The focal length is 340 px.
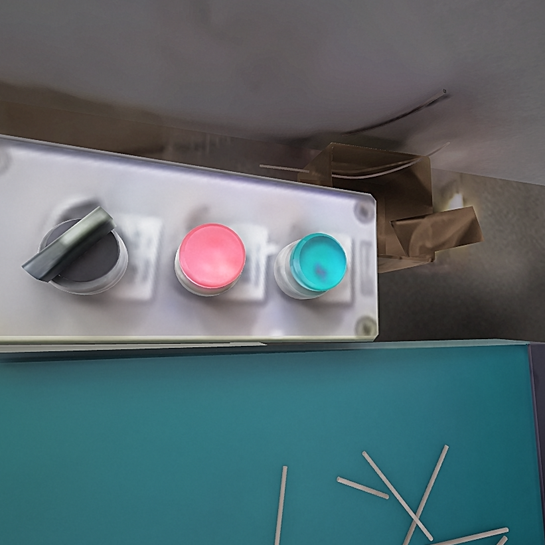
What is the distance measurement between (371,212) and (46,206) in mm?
143

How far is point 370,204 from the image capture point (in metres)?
0.175

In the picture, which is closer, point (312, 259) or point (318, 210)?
point (312, 259)

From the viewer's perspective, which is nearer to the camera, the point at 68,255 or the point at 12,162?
the point at 68,255

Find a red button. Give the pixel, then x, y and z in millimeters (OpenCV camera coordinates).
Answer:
[210,246], at (-22, -10, 128)

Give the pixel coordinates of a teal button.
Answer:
[307,259]

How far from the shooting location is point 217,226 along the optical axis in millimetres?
129

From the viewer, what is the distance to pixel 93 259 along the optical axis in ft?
0.409

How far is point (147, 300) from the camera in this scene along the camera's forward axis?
141 millimetres

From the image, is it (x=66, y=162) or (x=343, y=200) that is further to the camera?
(x=343, y=200)

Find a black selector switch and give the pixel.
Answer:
(89, 236)

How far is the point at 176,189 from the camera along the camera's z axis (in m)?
0.149

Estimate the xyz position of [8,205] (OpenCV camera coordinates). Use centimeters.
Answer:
(-9.5, -2.5, 13.2)

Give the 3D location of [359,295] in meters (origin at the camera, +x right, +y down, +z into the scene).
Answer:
(0.044, 0.011, 0.168)

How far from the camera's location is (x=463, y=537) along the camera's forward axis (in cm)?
18.7

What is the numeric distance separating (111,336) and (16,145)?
0.263 ft

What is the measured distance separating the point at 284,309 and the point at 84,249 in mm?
81

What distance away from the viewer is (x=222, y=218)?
0.502 feet

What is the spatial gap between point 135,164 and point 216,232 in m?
0.049

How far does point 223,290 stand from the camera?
0.139m
